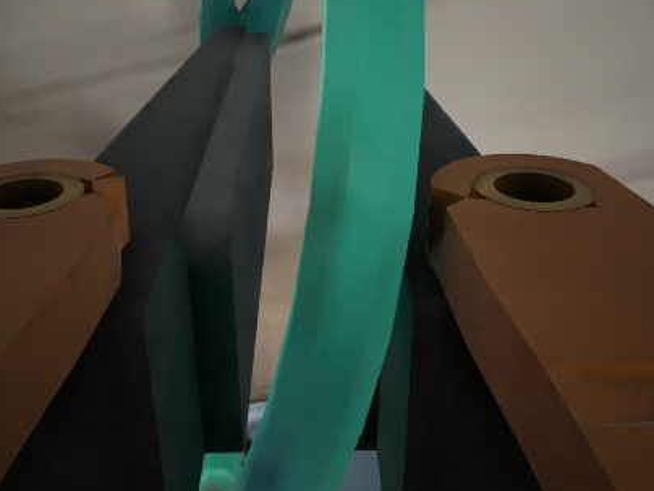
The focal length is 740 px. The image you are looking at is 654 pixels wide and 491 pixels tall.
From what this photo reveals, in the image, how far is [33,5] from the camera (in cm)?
12.3

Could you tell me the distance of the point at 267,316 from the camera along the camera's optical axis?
150 millimetres

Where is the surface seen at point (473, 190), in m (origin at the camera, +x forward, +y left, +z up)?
(0.038, -0.007, 0.003)

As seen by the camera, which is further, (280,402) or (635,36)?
(635,36)

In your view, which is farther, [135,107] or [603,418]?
[135,107]

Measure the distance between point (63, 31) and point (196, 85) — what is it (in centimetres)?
6.3

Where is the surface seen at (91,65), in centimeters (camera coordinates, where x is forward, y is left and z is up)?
(12.7, 4.1, 3.1)

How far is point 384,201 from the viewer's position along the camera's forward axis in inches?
1.37

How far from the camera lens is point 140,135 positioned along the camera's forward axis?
6.0cm

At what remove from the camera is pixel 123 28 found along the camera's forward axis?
0.125 m

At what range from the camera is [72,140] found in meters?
0.133

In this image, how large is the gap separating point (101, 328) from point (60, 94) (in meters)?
0.106

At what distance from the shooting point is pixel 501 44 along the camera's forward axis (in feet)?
0.416

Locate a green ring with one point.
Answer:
[369,154]

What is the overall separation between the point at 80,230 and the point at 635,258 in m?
0.024

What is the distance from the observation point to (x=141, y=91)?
5.09 inches
